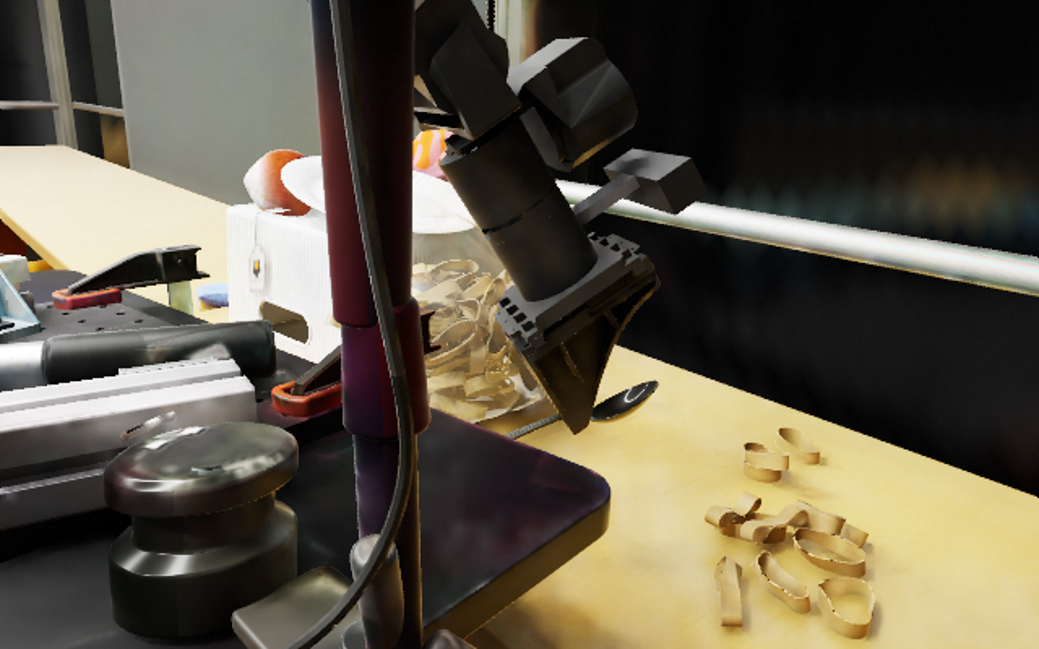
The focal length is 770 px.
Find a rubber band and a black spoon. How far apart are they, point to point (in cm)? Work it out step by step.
Rubber band: at (796, 597), depth ≈ 47.5 cm
Black spoon: at (617, 406), depth ≈ 55.6 cm
Gap in the image plane ≈ 14.8 cm
Depth gap = 55.6 - 47.5 = 8.1 cm
Total distance = √(gap in the image plane² + depth gap²) = √(14.8² + 8.1²) = 16.9 cm
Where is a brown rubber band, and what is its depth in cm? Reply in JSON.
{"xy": [783, 432], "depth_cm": 71.7}
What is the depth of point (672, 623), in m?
0.468
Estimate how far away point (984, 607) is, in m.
0.493
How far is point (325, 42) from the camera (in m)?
0.170
